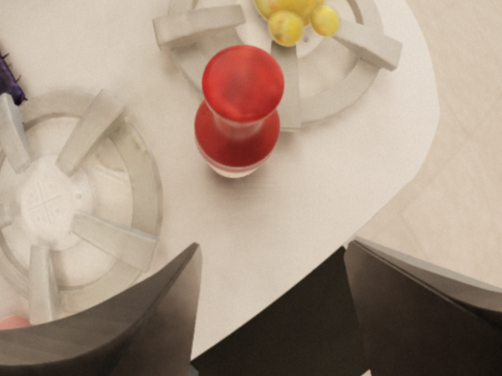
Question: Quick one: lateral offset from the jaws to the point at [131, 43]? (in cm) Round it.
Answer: left 8 cm

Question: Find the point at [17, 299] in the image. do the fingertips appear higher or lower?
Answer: higher

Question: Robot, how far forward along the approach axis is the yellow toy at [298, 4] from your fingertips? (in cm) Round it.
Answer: 9 cm

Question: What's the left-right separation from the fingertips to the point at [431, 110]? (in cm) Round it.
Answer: right 11 cm

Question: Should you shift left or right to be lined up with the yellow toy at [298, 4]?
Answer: right

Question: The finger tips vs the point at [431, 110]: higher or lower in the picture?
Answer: lower

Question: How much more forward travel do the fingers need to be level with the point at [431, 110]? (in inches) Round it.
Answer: 4 in

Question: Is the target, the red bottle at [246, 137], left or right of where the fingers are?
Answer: left

